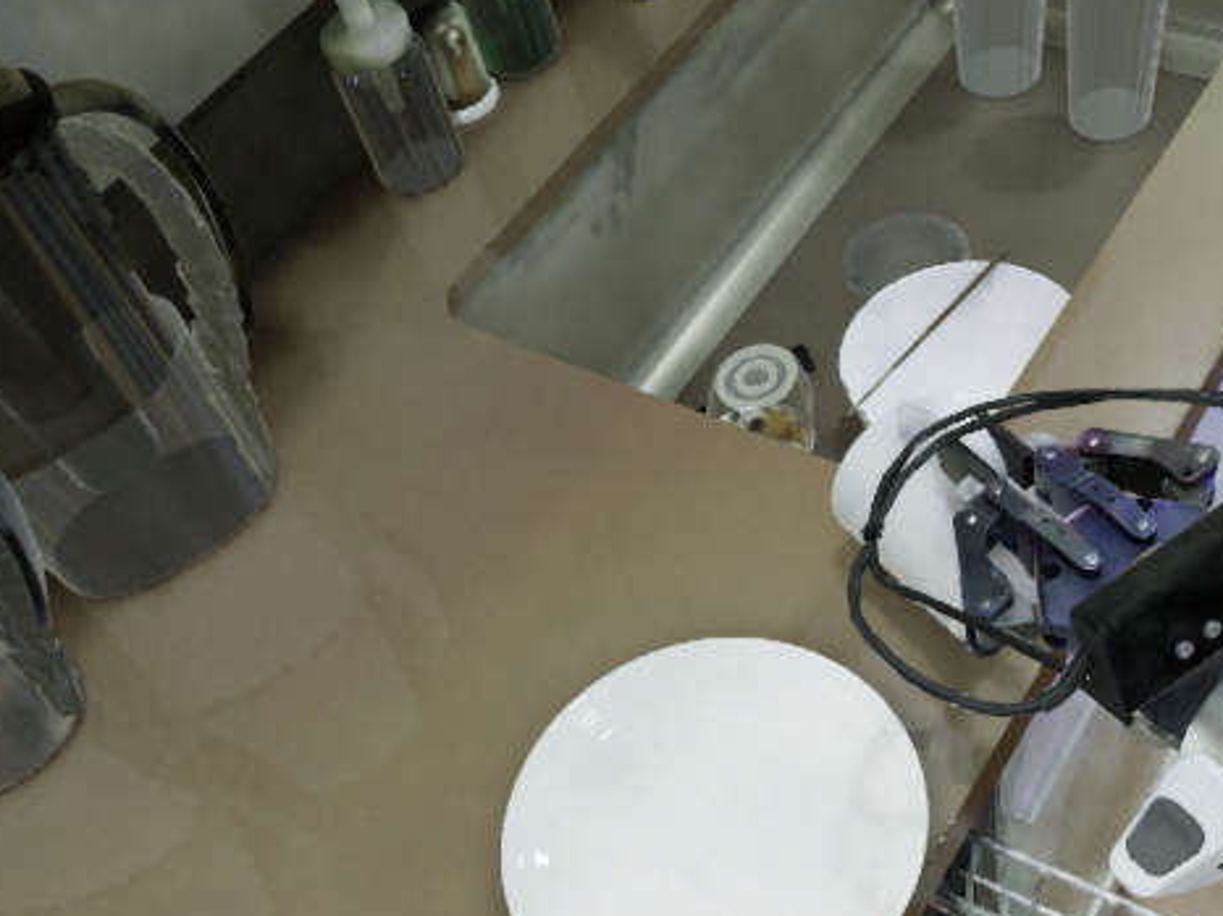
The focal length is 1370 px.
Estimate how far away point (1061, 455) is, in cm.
58.9
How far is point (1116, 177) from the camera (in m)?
1.19
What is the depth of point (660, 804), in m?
0.66
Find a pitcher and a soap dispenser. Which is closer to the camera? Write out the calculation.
Pitcher: pixel (114, 384), depth ≈ 70.8 cm
Soap dispenser: pixel (405, 124), depth ≈ 92.7 cm
Comparison: 70.8 < 92.7
Answer: pitcher
